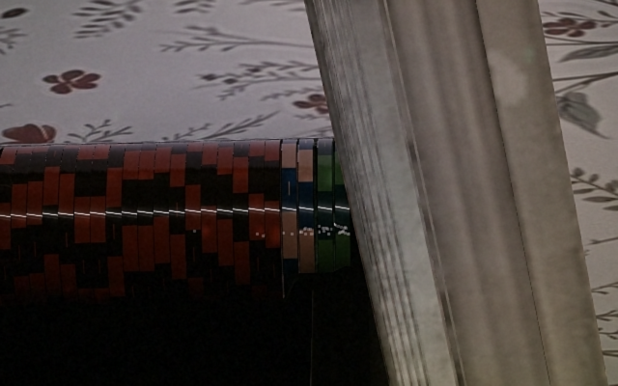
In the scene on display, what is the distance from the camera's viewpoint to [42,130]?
66.3 cm

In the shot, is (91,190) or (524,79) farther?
(91,190)

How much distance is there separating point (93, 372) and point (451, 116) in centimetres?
20.0

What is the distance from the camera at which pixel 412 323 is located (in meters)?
0.354

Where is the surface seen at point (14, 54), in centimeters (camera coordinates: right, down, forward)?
(-8.6, -4.0, 71.7)

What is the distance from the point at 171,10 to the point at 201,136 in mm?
101

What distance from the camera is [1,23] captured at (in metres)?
0.741

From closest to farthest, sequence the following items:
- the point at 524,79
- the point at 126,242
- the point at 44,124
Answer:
1. the point at 524,79
2. the point at 126,242
3. the point at 44,124

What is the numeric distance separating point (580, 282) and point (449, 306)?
0.019 m

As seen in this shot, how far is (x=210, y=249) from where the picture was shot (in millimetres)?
521

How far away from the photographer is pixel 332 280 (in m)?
0.517

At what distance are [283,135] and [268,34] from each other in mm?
78

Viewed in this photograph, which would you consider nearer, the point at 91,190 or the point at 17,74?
the point at 91,190

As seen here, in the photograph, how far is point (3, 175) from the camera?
0.527 m

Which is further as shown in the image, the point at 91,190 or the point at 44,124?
the point at 44,124

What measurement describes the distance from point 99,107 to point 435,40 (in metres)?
0.347

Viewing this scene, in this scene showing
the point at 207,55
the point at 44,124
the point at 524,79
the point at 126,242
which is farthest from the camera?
the point at 207,55

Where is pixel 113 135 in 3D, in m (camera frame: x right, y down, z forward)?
(-0.052, -0.015, 0.658)

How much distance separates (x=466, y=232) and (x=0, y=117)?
13.44 inches

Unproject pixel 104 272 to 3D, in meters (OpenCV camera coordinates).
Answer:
(-0.043, 0.017, 0.523)

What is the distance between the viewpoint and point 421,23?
13.25 inches

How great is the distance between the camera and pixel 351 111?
1.120ft

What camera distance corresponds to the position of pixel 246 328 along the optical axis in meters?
0.521
